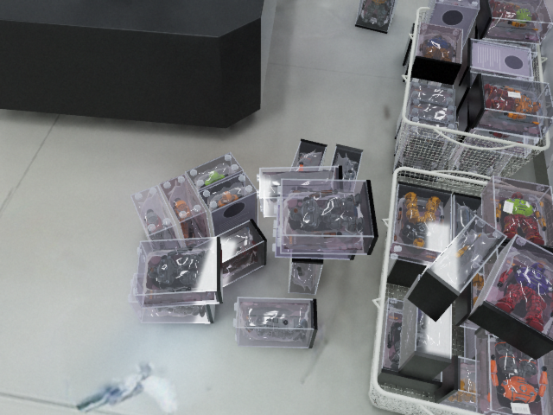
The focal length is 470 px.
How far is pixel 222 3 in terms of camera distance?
2.626ft

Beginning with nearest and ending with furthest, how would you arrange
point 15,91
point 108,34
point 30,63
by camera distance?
point 108,34 < point 30,63 < point 15,91

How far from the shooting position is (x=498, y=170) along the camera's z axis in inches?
32.97

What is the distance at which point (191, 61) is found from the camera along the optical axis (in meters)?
0.79

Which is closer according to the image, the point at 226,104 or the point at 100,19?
the point at 100,19

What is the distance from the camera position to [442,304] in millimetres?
575

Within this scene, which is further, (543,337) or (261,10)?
(261,10)

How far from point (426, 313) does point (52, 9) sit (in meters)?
0.76

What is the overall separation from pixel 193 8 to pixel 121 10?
0.12 meters

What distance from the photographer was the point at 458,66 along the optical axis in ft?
2.83

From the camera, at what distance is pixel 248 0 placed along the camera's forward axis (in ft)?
2.65

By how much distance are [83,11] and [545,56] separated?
33.21 inches

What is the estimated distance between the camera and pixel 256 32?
797 millimetres

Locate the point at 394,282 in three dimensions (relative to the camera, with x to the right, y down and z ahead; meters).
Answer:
(0.197, 0.125, 0.778)

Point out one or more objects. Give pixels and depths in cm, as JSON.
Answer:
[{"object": "case", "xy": [344, 219], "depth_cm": 56.5}]

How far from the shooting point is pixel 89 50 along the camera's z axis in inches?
31.18

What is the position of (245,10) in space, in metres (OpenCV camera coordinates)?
(-0.052, -0.333, 0.790)

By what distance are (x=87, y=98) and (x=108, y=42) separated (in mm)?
151
